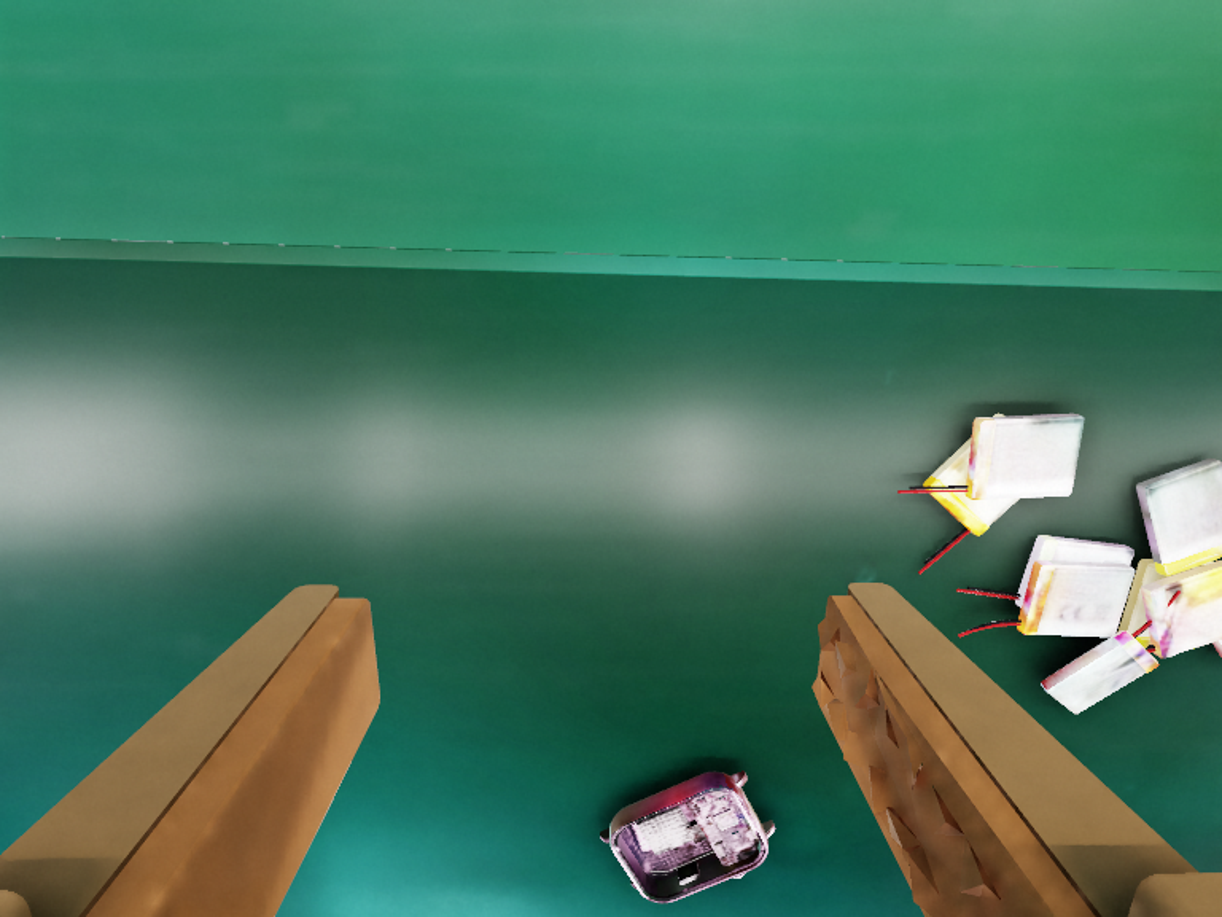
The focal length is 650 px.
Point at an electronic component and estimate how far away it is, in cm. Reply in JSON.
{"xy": [691, 847], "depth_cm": 21.2}
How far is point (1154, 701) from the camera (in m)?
0.20
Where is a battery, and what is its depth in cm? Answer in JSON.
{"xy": [980, 510], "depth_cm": 17.8}
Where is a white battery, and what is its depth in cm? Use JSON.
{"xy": [1087, 690], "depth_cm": 19.1}
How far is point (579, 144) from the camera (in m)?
0.15
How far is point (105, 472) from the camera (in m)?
0.17
